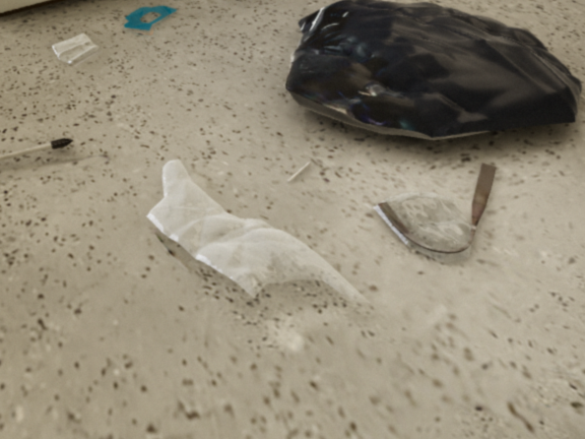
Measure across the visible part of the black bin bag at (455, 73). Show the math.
Real size ≈ 27.4 cm
Edges: (291, 53), (582, 89)
Apparent size = √((582 − 291)² + (89 − 53)²) = 293 px
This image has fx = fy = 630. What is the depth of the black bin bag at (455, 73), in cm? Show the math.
Depth = focal length × real size ÷ apparent size = 630 × 27.4 ÷ 293 = 58.9 cm
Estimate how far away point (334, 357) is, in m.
0.402
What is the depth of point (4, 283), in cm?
43.9
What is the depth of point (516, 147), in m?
0.566
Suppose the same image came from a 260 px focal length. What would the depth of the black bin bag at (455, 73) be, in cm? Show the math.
Depth = focal length × real size ÷ apparent size = 260 × 27.4 ÷ 293 = 24.3 cm
